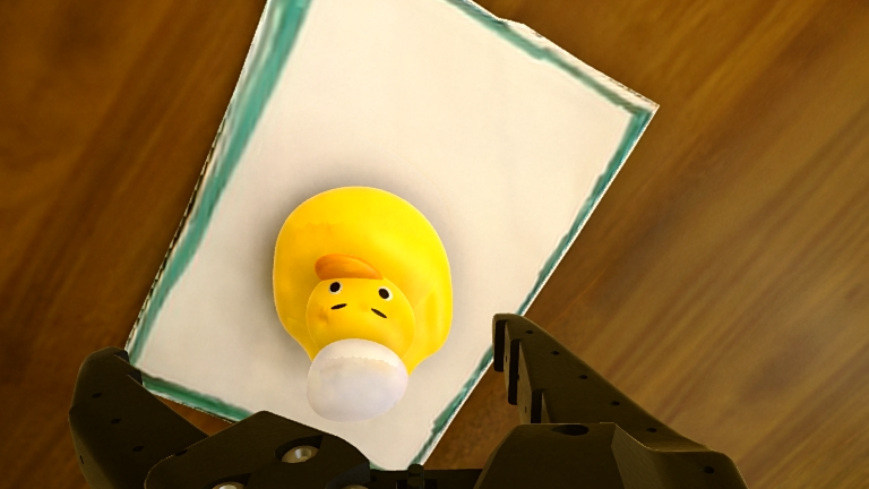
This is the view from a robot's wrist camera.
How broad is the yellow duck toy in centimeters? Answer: Something like 4.9 cm.
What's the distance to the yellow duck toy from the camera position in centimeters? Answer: 20.2 cm or so.
